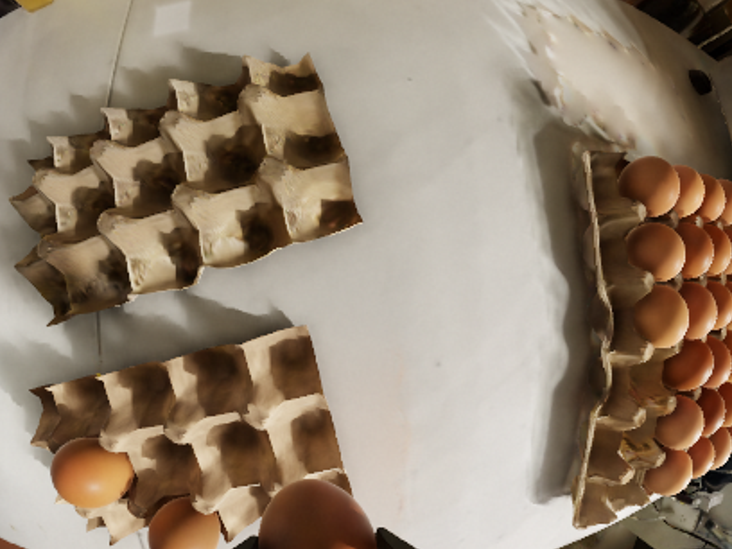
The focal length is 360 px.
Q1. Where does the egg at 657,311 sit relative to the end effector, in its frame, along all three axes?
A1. Right: 22.4 centimeters; up: 8.2 centimeters; forward: 5.1 centimeters.

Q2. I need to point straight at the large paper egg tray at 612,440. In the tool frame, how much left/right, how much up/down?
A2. Right: 22.1 centimeters; down: 1.5 centimeters.

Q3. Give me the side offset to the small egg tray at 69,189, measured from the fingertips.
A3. Left: 15.8 centimeters.

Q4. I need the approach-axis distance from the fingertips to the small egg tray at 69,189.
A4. 7.2 centimeters.

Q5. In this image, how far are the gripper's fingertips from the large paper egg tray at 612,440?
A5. 23.5 centimeters.

